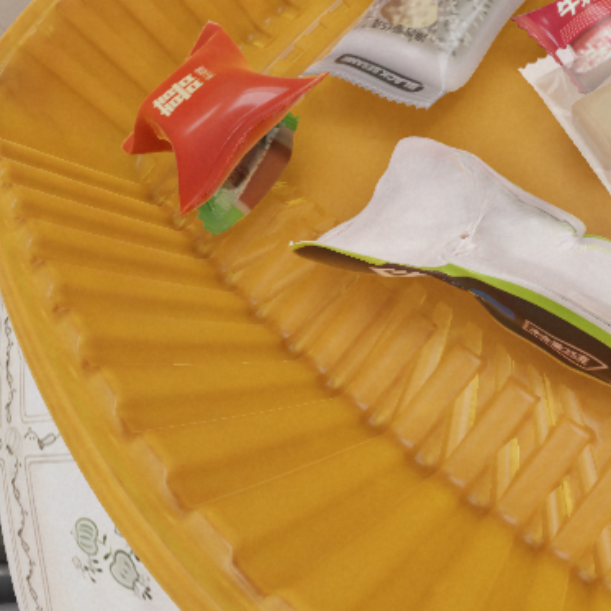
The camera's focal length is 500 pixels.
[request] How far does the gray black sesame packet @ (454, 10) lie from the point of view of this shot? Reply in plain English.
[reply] Somewhere near 4.5 in.
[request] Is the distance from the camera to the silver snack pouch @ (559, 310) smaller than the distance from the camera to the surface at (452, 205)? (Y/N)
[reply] Y
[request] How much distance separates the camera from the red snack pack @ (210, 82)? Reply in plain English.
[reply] Maybe 4.4 in.
